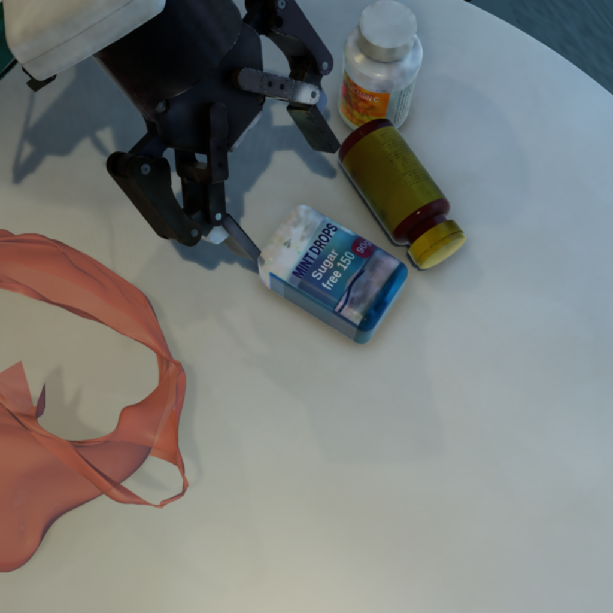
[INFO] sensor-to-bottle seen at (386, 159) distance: 52.4 cm
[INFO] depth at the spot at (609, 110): 59.8 cm
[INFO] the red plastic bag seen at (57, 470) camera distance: 44.9 cm
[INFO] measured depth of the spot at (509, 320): 53.8 cm
